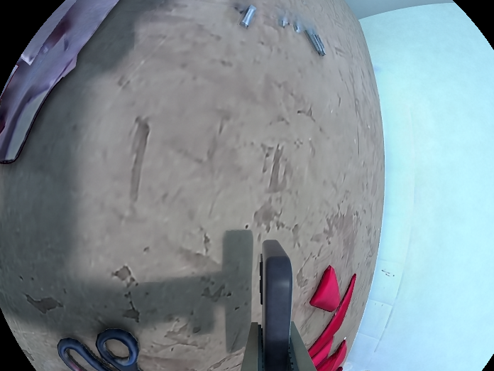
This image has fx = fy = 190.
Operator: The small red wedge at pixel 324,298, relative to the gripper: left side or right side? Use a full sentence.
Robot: To bring the tool in line with the small red wedge at pixel 324,298, nudge it right.
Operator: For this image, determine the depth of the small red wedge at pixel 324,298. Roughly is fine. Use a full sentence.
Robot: The camera is separated from the small red wedge at pixel 324,298 by 35 cm.
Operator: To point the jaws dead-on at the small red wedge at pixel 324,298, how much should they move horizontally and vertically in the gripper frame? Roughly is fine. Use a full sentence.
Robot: The alignment correction needed for the small red wedge at pixel 324,298 in the gripper's frame is 13 cm to the right and 10 cm down.
